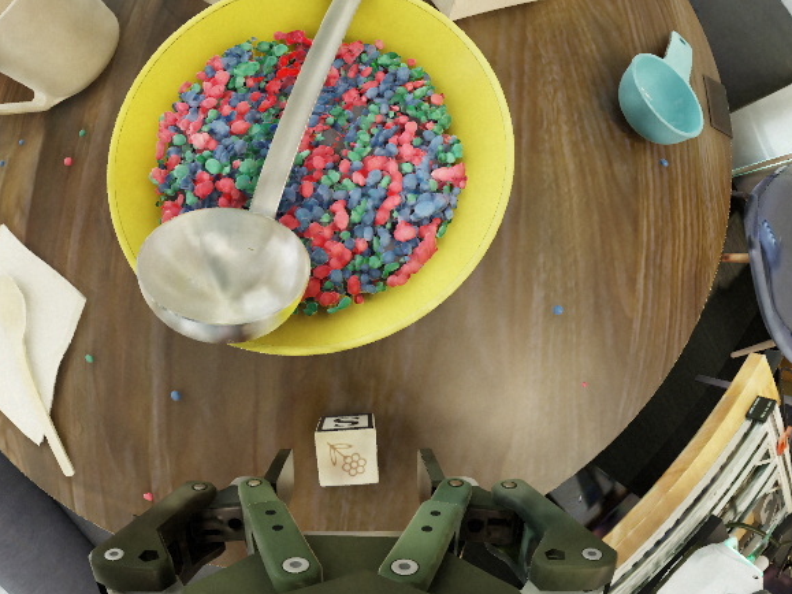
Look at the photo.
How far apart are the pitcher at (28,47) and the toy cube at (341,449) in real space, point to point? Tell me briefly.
Approximately 290 millimetres.
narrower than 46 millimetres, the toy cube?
Yep
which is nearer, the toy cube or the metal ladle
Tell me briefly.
The metal ladle is nearer.
